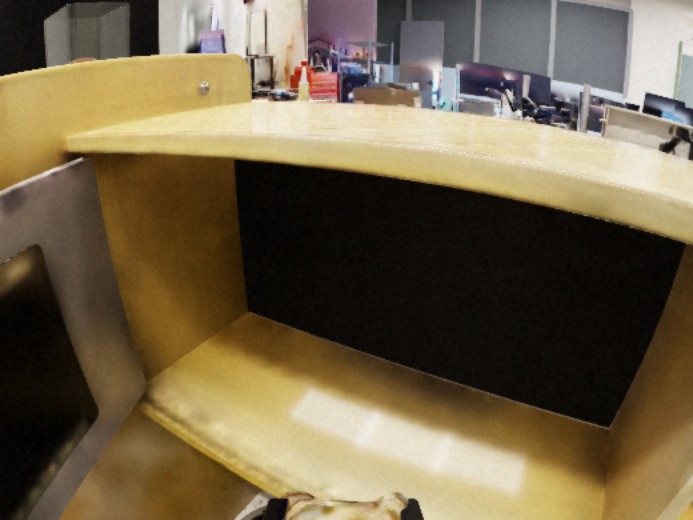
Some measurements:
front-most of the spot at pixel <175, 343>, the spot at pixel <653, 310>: The spot at pixel <653, 310>
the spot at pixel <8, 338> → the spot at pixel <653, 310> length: 32.4 cm
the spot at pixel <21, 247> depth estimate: 14.6 cm
